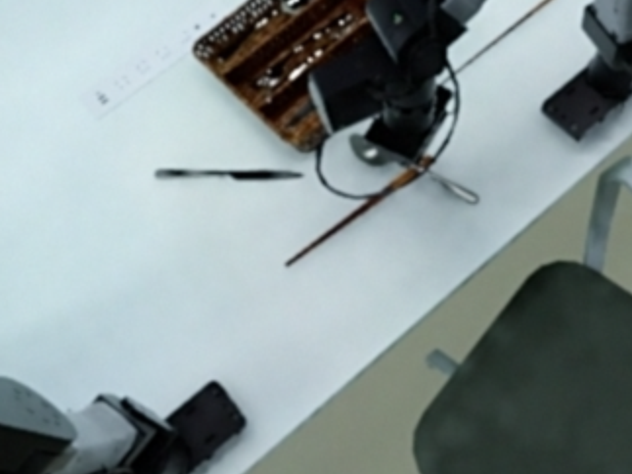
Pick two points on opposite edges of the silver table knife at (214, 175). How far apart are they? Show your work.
Real size: about 21.7 cm
Edge pixels: (153, 175), (305, 175)
Size in the image = 305 - 153 = 152 px
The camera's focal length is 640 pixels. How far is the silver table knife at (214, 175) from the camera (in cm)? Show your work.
Depth = focal length * real size / size in the image = 640 * 21.7 / 152 = 91.4 cm
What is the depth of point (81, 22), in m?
1.042
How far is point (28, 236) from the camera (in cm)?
89.8
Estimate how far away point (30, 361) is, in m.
0.825
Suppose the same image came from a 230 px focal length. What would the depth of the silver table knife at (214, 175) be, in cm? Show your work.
Depth = focal length * real size / size in the image = 230 * 21.7 / 152 = 32.8 cm
